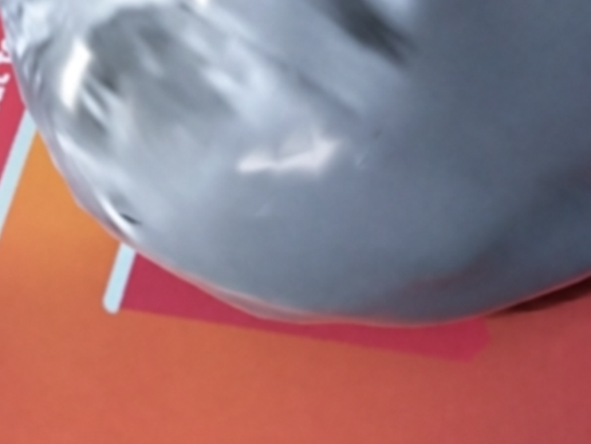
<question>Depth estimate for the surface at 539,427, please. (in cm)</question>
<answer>54.7</answer>
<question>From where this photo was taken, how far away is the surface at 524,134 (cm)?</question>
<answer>49.0</answer>
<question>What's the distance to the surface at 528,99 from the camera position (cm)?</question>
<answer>48.4</answer>
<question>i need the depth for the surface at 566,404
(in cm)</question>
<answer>54.6</answer>
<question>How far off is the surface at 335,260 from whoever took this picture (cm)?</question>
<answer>51.3</answer>
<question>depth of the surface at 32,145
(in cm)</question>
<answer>65.2</answer>
